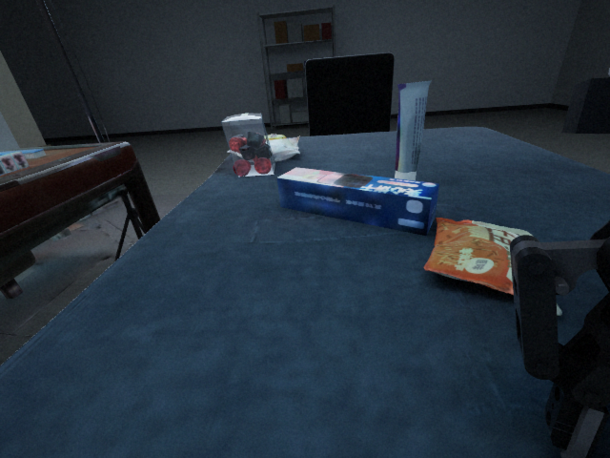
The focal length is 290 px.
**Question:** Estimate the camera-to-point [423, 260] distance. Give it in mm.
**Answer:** 301mm

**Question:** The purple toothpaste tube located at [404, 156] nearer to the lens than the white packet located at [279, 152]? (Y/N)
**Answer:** Y

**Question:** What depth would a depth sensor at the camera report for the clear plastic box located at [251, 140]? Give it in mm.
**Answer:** 567mm

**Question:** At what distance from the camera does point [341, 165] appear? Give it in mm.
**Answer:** 620mm

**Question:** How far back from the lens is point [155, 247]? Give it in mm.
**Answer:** 368mm

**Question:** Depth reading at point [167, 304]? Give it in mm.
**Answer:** 271mm

